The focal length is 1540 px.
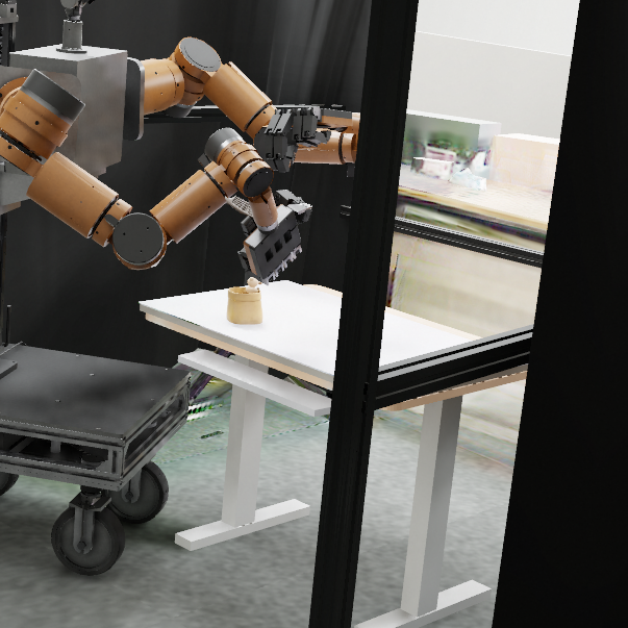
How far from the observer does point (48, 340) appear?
15.045ft

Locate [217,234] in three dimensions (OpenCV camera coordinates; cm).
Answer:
(-32.0, -26.2, 508.9)

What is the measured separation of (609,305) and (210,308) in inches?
65.13

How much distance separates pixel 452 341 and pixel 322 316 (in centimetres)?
32.5

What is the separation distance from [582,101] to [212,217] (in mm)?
3188

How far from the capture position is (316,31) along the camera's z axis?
4653mm

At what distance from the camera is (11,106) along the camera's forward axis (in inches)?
117.26

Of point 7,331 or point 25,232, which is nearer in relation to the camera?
point 7,331

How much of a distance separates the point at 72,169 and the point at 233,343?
620 mm

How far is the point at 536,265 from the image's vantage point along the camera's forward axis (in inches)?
169.56

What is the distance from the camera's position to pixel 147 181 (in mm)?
4696

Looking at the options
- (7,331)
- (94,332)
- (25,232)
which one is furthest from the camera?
(94,332)

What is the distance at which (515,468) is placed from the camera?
6.790 feet

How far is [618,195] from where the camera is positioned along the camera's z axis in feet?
6.787

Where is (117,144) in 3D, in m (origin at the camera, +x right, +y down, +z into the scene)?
(-0.470, -0.405, 3.674)

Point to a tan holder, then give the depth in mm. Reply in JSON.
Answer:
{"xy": [250, 314], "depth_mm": 3510}

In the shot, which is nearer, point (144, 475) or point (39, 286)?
point (144, 475)

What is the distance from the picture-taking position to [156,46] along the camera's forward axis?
4.540 meters
